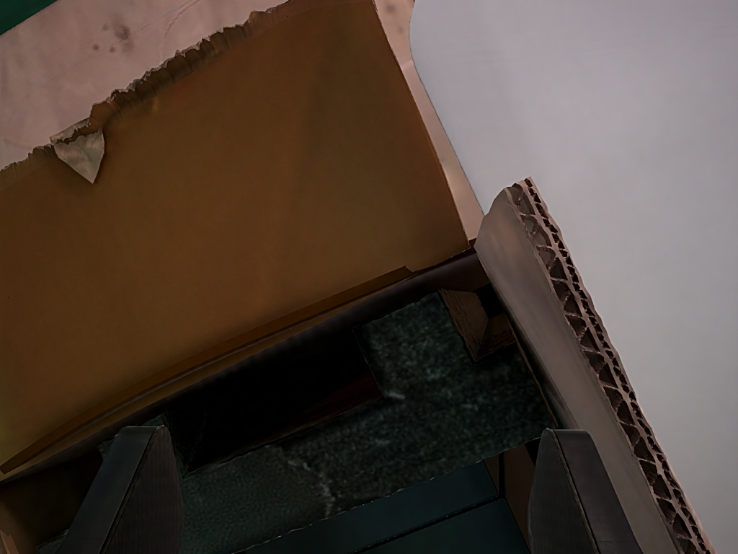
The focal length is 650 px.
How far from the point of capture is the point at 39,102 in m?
0.960

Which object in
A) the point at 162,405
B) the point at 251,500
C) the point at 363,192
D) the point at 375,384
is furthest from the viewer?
the point at 375,384

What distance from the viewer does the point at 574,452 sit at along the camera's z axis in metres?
0.083

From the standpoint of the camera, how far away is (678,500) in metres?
0.125

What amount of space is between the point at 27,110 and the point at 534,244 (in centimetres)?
101.8

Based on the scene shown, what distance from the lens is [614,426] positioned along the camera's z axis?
135 millimetres

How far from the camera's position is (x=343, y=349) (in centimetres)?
70.6

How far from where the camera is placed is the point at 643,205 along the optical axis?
0.323m

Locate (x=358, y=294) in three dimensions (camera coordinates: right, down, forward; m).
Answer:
(-0.005, 0.008, 0.291)

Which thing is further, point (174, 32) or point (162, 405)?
point (174, 32)

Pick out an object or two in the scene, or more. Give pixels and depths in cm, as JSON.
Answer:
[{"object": "black foam insert", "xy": [333, 412], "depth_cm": 34.4}]

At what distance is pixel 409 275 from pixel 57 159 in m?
0.189

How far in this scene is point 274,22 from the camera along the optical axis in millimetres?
301

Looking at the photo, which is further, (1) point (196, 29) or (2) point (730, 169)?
(1) point (196, 29)

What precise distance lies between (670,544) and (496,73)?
0.844ft

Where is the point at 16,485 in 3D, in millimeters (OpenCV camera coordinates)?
(-186, 110, 345)

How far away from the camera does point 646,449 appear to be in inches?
5.01

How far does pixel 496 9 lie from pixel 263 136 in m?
0.142
